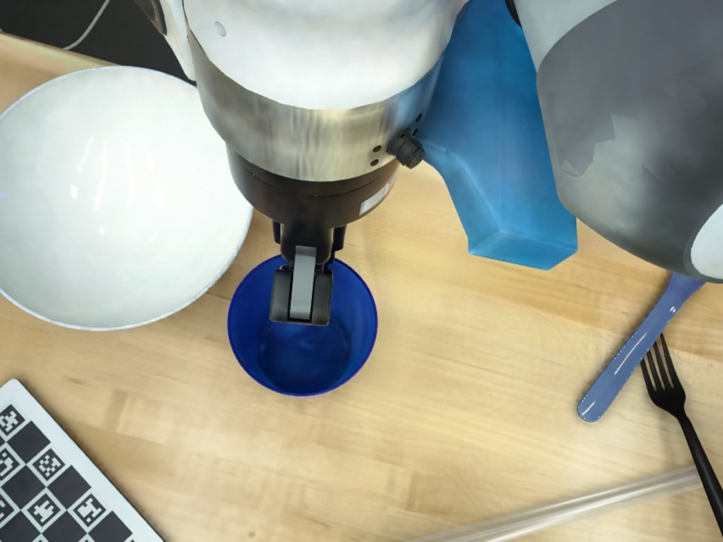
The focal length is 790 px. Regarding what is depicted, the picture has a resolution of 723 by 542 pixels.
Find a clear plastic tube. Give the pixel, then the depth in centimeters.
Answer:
[667, 484], 53.4 centimeters

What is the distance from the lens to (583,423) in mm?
549

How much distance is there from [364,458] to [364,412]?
0.101ft

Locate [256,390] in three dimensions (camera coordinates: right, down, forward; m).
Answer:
(-0.072, 0.082, 0.543)

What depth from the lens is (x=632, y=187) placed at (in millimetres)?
169

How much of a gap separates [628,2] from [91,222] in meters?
0.465

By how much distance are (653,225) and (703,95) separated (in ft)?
0.113

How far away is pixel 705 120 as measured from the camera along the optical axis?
0.150m

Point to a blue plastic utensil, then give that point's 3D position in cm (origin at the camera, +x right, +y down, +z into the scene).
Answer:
(606, 389), at (17.3, 8.3, 55.1)

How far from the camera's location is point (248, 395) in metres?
0.542

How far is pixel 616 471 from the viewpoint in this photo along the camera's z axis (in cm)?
54.2

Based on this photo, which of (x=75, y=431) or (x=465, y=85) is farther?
(x=75, y=431)

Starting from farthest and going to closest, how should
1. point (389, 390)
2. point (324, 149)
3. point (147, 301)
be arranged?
point (389, 390), point (147, 301), point (324, 149)

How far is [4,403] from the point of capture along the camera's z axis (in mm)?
526

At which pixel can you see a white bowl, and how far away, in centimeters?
(150, 229), 56.2 centimeters

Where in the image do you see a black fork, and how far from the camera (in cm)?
(671,402), 54.8 cm

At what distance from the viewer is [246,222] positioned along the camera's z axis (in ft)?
1.631

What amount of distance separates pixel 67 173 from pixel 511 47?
356 millimetres

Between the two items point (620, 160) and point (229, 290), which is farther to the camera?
point (229, 290)

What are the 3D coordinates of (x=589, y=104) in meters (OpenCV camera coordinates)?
(0.049, -0.036, 0.168)

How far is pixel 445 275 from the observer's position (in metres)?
0.572
